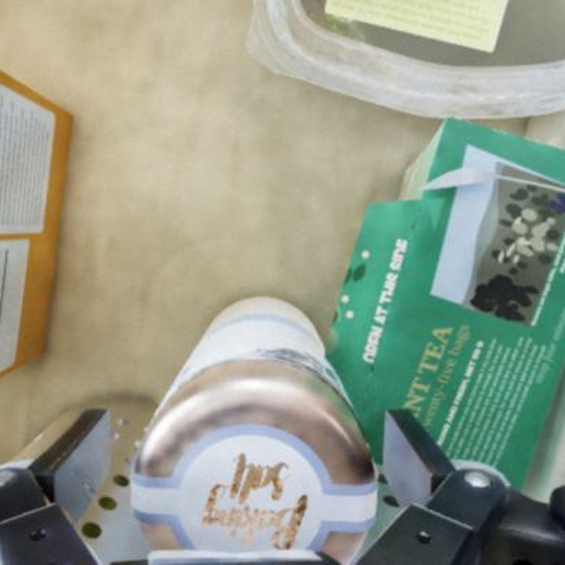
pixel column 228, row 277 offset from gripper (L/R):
Left: 14 mm.
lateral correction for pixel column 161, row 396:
Left.
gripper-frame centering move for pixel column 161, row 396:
Left: 53 mm / down: 32 mm.
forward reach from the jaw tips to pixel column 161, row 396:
100 mm.
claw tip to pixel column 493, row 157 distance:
123 mm.
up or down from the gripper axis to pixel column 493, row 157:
Up.
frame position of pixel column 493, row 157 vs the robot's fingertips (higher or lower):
Higher.
